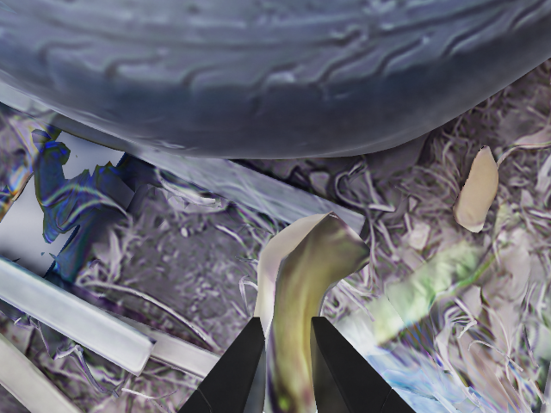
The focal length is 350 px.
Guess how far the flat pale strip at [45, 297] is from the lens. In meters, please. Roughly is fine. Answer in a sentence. The depth at the flat pale strip at [45, 297] is 0.29 m.
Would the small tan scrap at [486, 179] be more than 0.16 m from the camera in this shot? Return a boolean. True
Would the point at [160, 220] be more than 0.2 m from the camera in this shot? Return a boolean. True
